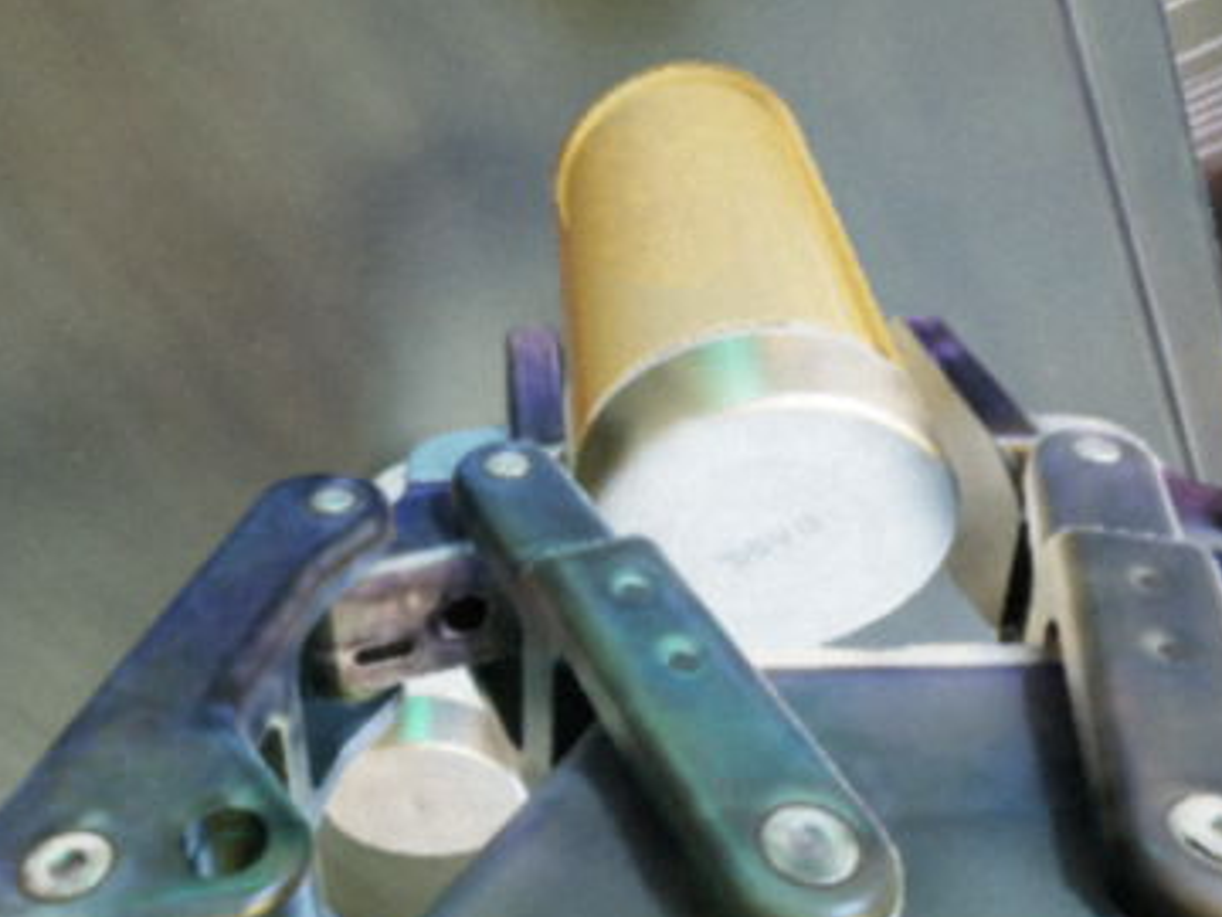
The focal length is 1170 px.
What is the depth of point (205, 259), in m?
0.269
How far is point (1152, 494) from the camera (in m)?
0.113
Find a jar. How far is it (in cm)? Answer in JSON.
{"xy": [717, 242], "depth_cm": 15.0}
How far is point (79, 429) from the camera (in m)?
0.306
